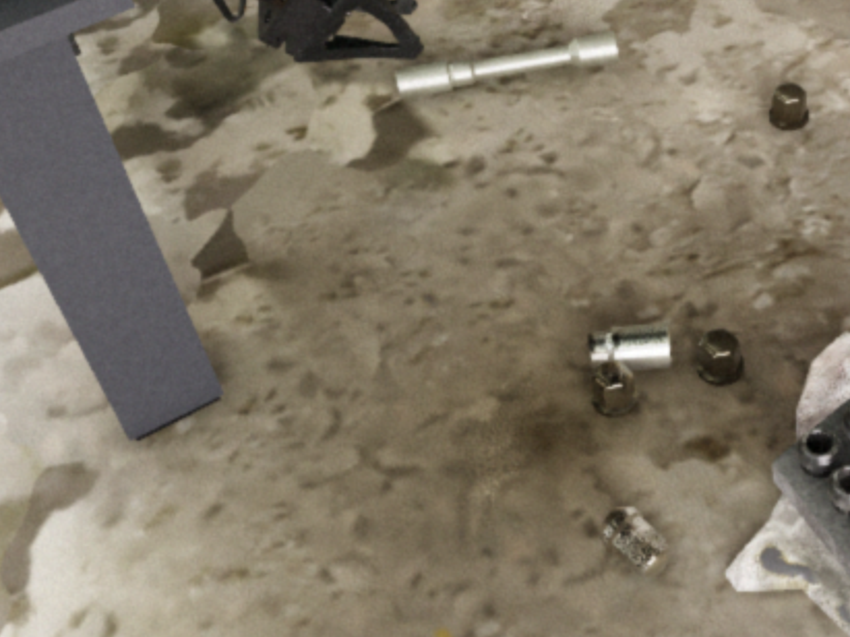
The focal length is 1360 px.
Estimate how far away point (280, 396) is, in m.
0.763
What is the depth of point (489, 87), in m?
0.940
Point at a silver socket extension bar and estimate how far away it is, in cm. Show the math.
Position in the image: (586, 44)
Opposite edges: (397, 83), (616, 46)
Apparent size = sqrt((616 - 397)**2 + (83 - 46)**2) = 222 px
Real size ~ 15.1 cm
Depth = focal length * real size / apparent size = 1360 * 15.1 / 222 = 92.5 cm
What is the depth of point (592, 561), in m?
0.659
